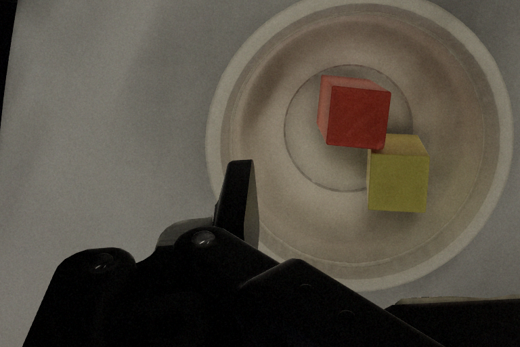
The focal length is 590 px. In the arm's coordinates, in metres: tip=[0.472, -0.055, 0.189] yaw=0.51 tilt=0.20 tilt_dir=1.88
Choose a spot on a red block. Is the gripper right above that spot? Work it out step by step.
Red block: at (343, 99)
Going straight down, the gripper lands at: (353, 107)
Error right in the picture: about -0.004 m
Error up in the picture: about 0.005 m
Picture right, in the arm's axes = (cos(yaw), sin(yaw)) = (cos(0.51), sin(0.51)) = (0.873, 0.488)
Picture up, in the arm's axes = (-sin(yaw), cos(yaw)) = (-0.488, 0.873)
Move = error right * picture right + error up * picture up = -0.004 * (0.873, 0.488) + 0.005 * (-0.488, 0.873) = (-0.006, 0.002) m
New position = tip + move = (0.472, -0.055) + (-0.006, 0.002) = (0.466, -0.053) m
Distance to move = sqrt((-0.006)^2 + 0.002^2) = 0.006 m
Lined up (within 0.02 m)? 0.006 < 0.02, so yes
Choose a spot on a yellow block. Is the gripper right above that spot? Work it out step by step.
Yellow block: at (408, 177)
Going straight down, the gripper lands at: (353, 107)
Error right in the picture: about 0.026 m
Error up in the picture: about -0.035 m
Picture right, in the arm's axes = (cos(yaw), sin(yaw)) = (cos(0.51), sin(0.51)) = (0.873, 0.488)
Picture up, in the arm's axes = (-sin(yaw), cos(yaw)) = (-0.488, 0.873)
Move = error right * picture right + error up * picture up = 0.026 * (0.873, 0.488) + (-0.035) * (-0.488, 0.873) = (0.040, -0.018) m
New position = tip + move = (0.472, -0.055) + (0.040, -0.018) = (0.512, -0.073) m
Distance to move = sqrt(0.040^2 + (-0.018)^2) = 0.044 m
Lined up (within 0.02 m)? 0.044 >= 0.02, so no
